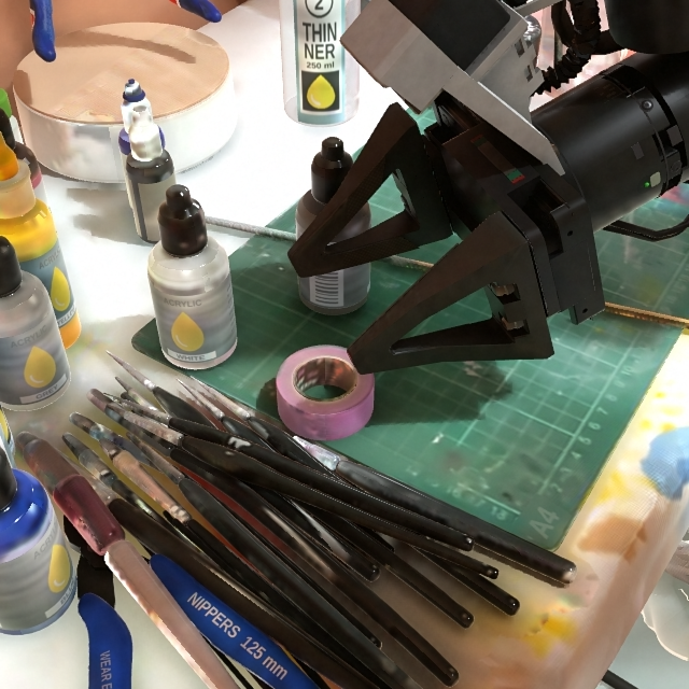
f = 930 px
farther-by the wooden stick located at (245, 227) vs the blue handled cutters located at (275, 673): 19.2 cm
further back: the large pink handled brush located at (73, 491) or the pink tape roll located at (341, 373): the pink tape roll
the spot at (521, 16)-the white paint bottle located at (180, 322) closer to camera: the spot at (521, 16)
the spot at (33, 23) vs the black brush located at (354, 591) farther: the spot at (33, 23)
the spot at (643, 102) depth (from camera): 36.2 cm
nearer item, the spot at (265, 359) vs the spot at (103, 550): the spot at (103, 550)
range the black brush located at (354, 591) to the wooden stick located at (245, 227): 23.6 cm
